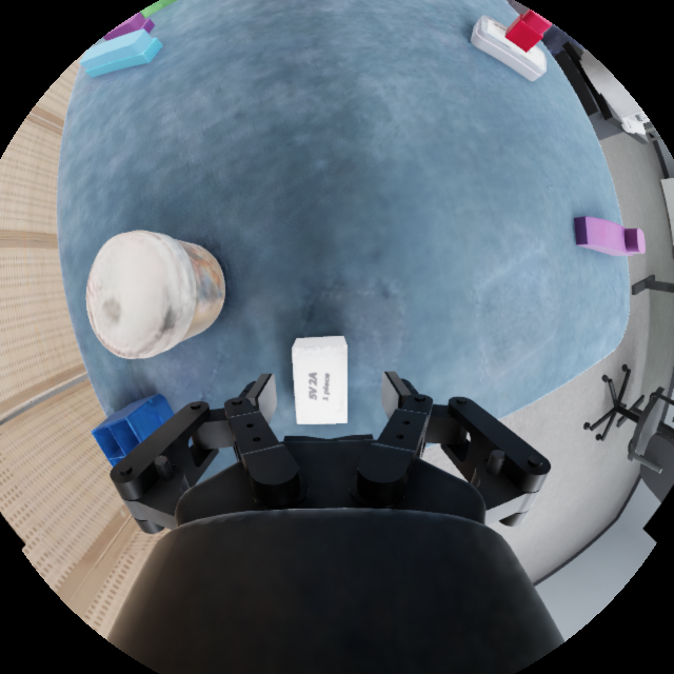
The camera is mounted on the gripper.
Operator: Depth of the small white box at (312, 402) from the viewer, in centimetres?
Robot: 17.7
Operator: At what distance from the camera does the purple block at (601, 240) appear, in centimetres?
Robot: 16.2
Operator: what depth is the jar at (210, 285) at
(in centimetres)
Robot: 14.9
